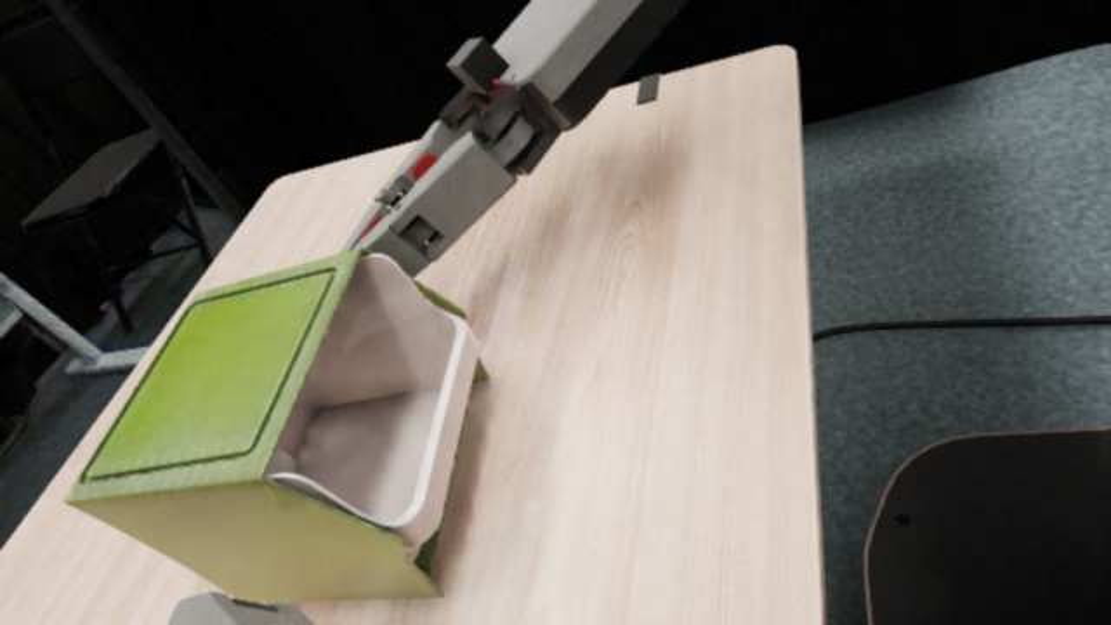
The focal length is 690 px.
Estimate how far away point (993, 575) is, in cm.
58.4
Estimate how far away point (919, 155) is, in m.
1.31
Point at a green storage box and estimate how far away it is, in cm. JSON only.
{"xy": [190, 419], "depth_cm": 32.5}
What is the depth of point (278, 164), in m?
2.08
